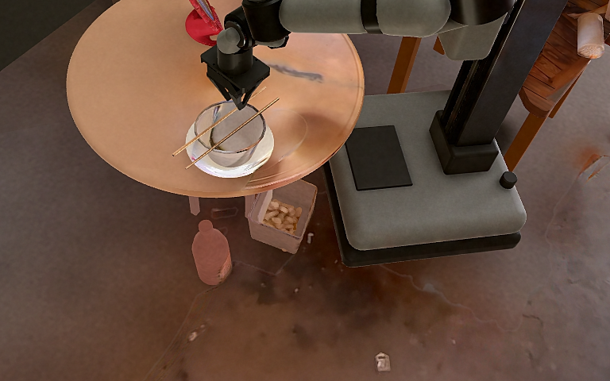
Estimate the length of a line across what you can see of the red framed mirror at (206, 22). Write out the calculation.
Real size ≈ 8.5 cm
Edges: (186, 19), (221, 25)
Size in the image = √((221 - 186)² + (25 - 19)²) = 36 px
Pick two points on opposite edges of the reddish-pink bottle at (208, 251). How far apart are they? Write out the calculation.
Real size ≈ 8.7 cm
Edges: (193, 256), (228, 247)
Size in the image = √((228 - 193)² + (256 - 247)²) = 36 px
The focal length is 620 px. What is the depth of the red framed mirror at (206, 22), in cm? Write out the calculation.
Depth = focal length × real size / size in the image = 620 × 8.5 / 36 = 146.4 cm
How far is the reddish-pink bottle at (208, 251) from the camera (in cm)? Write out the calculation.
Depth = focal length × real size / size in the image = 620 × 8.7 / 36 = 149.8 cm
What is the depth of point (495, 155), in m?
1.585
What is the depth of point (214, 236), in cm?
148.9
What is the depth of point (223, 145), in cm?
123.1
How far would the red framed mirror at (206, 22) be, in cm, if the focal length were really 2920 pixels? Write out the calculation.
Depth = focal length × real size / size in the image = 2920 × 8.5 / 36 = 689.4 cm
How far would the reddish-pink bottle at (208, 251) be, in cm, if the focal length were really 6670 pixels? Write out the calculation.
Depth = focal length × real size / size in the image = 6670 × 8.7 / 36 = 1611.9 cm
